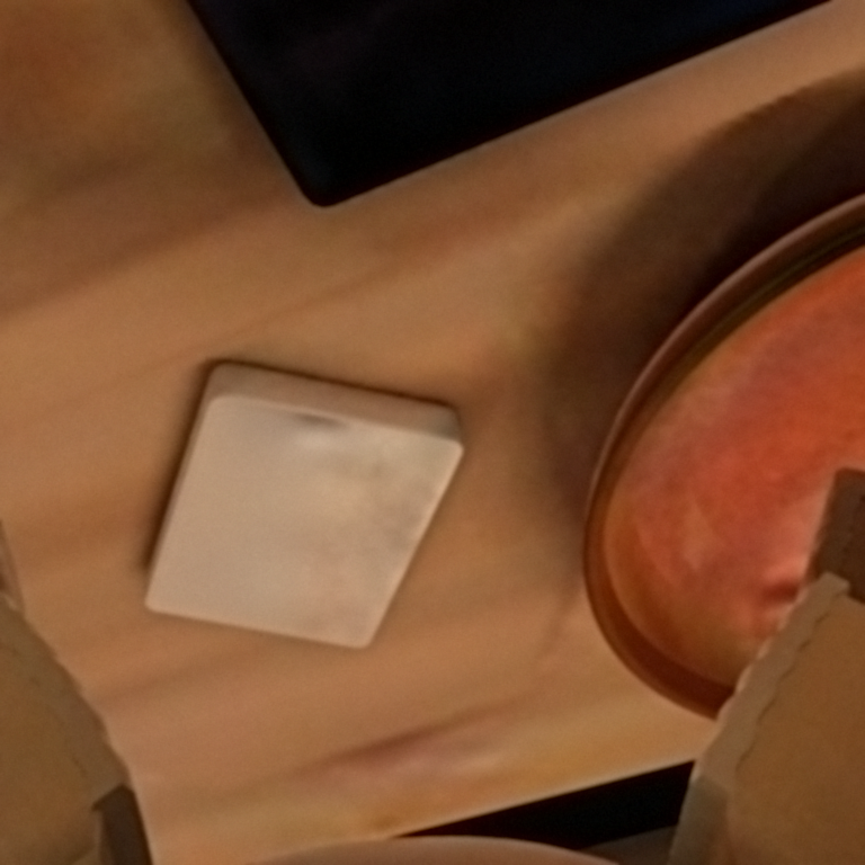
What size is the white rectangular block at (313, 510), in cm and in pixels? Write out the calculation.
Actual span: about 7.5 cm
Opposite edges: (176, 483), (423, 533)
Span in the image = sqrt((423 - 176)^2 + (533 - 483)^2) = 252 px
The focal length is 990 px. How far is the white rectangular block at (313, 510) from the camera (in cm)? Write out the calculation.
Distance from the camera = focal length * actual span / span in the image = 990 * 7.5 / 252 = 29.5 cm
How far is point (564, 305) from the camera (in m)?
0.276
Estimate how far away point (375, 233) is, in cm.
25.8
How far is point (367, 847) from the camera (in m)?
0.087
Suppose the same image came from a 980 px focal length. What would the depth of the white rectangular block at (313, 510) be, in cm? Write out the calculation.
Distance from the camera = focal length * actual span / span in the image = 980 * 7.5 / 252 = 29.2 cm
